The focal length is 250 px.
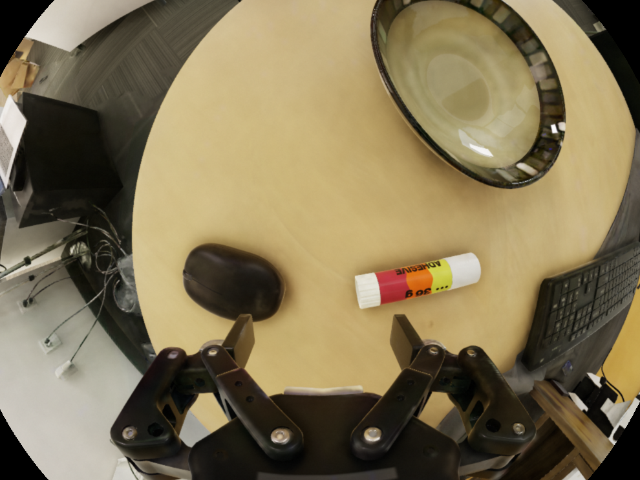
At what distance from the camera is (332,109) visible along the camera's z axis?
0.188 m

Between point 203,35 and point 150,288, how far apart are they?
1.171 metres

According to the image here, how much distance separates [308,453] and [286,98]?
0.743 ft

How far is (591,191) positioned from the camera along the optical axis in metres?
0.200

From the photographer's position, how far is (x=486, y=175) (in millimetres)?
149

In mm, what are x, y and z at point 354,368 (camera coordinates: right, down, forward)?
(37, 136, 237)

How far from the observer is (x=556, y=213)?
20.6 centimetres

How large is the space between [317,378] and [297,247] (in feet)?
0.481

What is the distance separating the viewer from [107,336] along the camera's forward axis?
929mm

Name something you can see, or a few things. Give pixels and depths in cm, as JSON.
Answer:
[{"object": "bowl", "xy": [517, 120], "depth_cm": 16.8}, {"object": "black keyboard", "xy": [581, 306], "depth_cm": 20.9}, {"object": "glue stick", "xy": [377, 285], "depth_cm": 19.0}]

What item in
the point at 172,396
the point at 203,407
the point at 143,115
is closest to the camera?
the point at 172,396

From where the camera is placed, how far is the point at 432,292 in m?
0.194

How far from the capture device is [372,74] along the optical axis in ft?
0.596

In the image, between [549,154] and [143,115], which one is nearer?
[549,154]

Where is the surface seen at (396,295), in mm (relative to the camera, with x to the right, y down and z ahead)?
(62, 45, 190)

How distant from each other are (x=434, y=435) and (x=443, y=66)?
26.6 cm

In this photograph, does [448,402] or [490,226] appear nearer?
[490,226]

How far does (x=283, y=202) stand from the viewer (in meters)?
0.203
